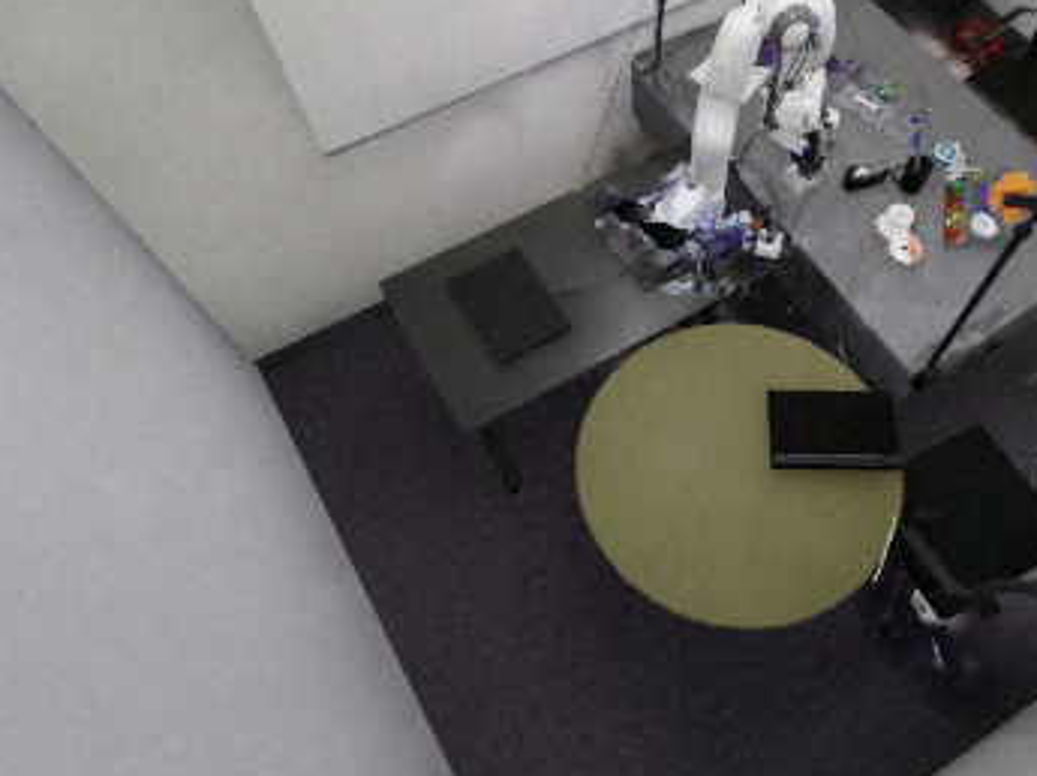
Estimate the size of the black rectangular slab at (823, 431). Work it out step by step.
True size: about 35.4 cm
Edge pixels: (769, 431), (894, 431)
Size in the image = 894 - 769 = 125 px
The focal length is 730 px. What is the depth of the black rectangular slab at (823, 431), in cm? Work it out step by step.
Distance from the camera = focal length * true size / size in the image = 730 * 35.4 / 125 = 206.7 cm
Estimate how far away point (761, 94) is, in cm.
255.3
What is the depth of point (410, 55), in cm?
217.7
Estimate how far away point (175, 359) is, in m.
1.91
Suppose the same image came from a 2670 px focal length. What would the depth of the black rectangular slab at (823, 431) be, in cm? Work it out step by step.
Distance from the camera = focal length * true size / size in the image = 2670 * 35.4 / 125 = 756.1 cm
